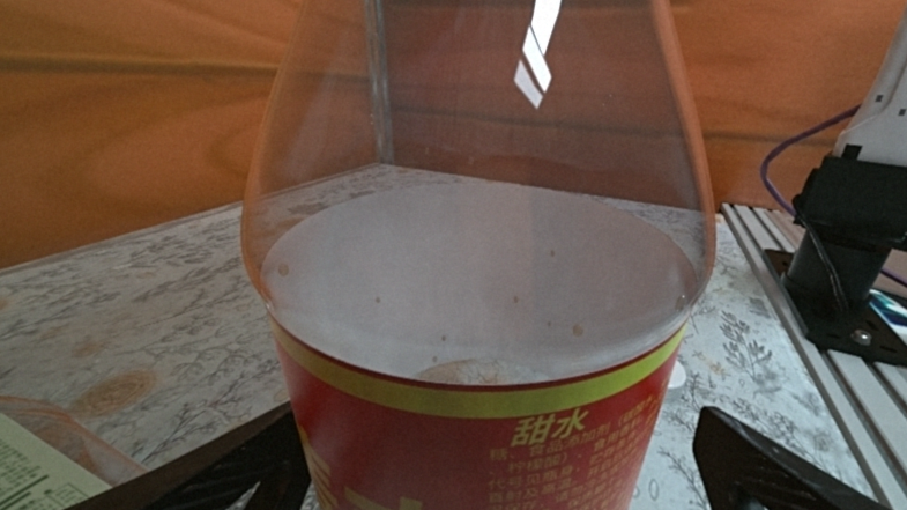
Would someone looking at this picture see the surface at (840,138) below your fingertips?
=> No.
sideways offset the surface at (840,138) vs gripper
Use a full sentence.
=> The lateral move that lines the hand up with the surface at (840,138) is 26.9 cm right.
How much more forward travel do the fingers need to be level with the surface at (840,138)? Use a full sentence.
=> The axial distance from the jaws to the surface at (840,138) is 25.1 cm.
